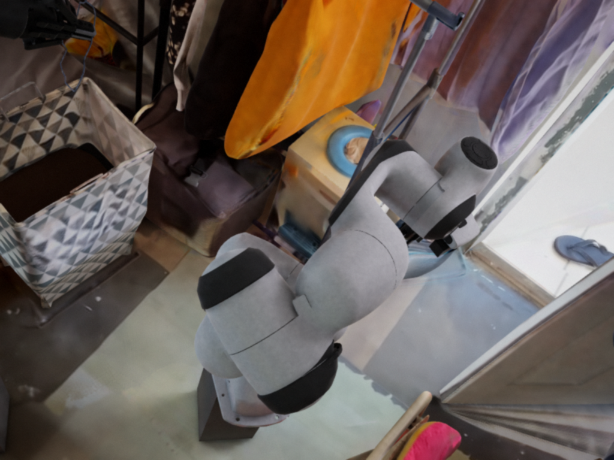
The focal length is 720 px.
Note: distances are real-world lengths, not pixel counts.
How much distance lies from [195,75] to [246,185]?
315 millimetres

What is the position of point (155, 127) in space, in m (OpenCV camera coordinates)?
(-0.394, -0.266, 1.867)

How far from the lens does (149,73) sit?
2.174 meters

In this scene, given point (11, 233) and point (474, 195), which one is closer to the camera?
point (474, 195)

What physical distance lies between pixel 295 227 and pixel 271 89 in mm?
646

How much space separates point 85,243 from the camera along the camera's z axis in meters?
1.694

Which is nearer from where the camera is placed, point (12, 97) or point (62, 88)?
point (62, 88)

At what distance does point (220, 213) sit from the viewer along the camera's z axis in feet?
6.018

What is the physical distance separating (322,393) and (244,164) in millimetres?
1102

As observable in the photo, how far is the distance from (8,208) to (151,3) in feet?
2.667

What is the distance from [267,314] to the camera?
855mm

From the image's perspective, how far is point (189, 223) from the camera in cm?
193.5

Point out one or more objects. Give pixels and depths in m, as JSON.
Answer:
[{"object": "orange shirt", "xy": [315, 71], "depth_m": 1.549}, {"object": "clothes rack", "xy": [384, 133], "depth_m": 1.630}, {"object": "sandal", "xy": [577, 248], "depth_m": 2.402}]

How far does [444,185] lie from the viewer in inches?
44.11

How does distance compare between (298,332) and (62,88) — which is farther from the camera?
(62,88)

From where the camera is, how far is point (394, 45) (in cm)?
181.9

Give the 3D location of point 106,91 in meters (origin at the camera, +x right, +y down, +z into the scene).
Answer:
(-0.591, -0.409, 2.117)

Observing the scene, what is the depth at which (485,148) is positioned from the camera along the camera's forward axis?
45.28 inches
